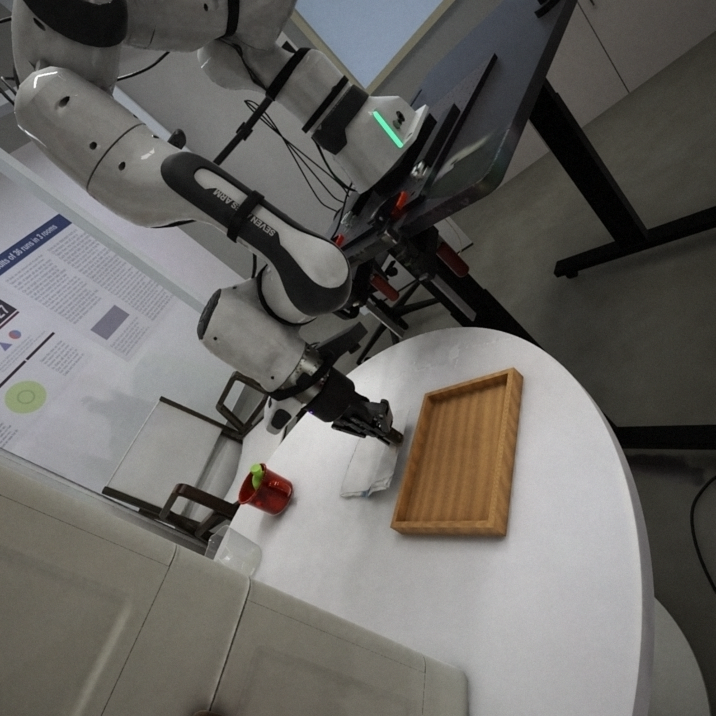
[request] How far is the red mug located at [271, 503] from where the picture was taken? Reply in plain English.
[reply] Approximately 895 mm.
[request] For this image, is the camera closer to the spot at [521, 265] or not, when compared with the white folded towel located at [359, 481]?
[reply] nope
[request] Can you tell how far the wooden tray located at [424, 420] is from the camera? Reply in plain English.
[reply] 713 mm, roughly.
[request] Can you see whether the spot at [273, 601] or the spot at [678, 564] is farther from the camera? Reply in plain English.
[reply] Probably the spot at [678, 564].
[request] Is the spot at [696, 177] located more distant from the camera compared to the spot at [255, 10]?
[reply] yep
